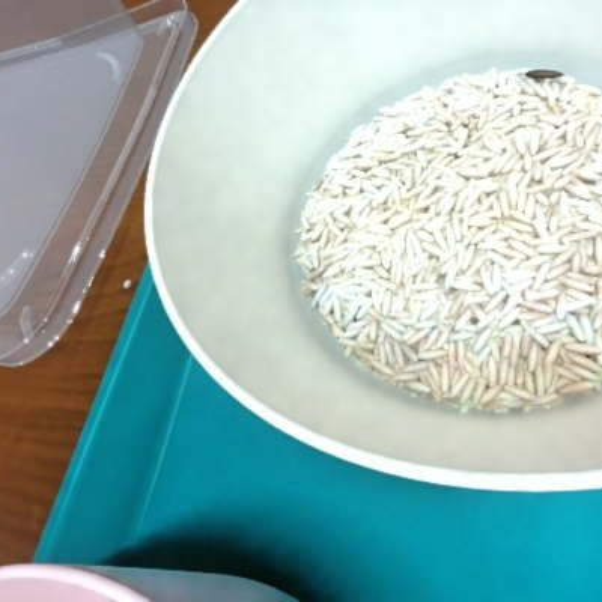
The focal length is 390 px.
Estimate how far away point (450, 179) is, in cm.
9.2
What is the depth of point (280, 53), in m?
0.10
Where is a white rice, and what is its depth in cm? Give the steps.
Location: (530, 361)
Opposite edges: (511, 293), (511, 407)
Span in pixels = 407 − 293 = 114 px
Actual span ≈ 2.3 cm
Depth = focal length × actual span ÷ span in pixels = 390 × 2.3 ÷ 114 = 7.9 cm
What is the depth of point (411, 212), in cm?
9.3
